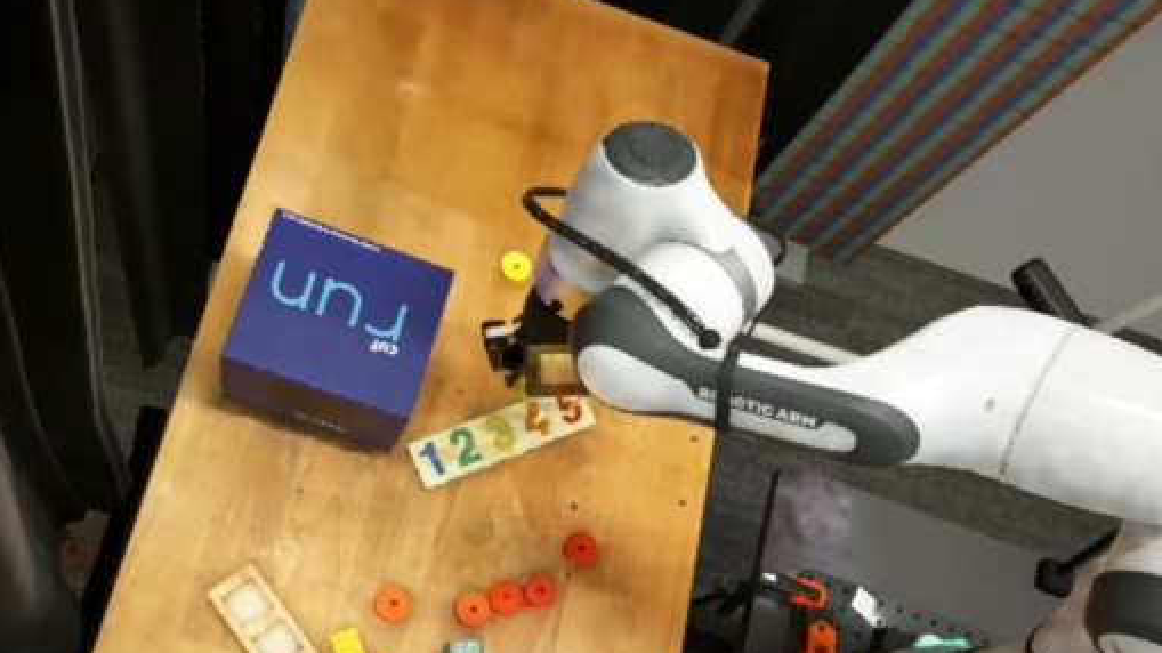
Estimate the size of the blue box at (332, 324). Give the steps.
Real size: about 18.9 cm
Endpoints: (244, 294), (429, 358)
Size in the image = sqrt((429 - 244)^2 + (358 - 294)^2) = 196 px
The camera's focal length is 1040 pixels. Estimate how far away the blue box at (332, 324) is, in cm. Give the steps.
Depth = focal length * real size / size in the image = 1040 * 18.9 / 196 = 100.3 cm
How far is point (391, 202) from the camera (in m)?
1.203
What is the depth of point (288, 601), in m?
1.057
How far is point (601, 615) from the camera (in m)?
1.128
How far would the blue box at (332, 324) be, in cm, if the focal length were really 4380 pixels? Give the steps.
Depth = focal length * real size / size in the image = 4380 * 18.9 / 196 = 422.4 cm
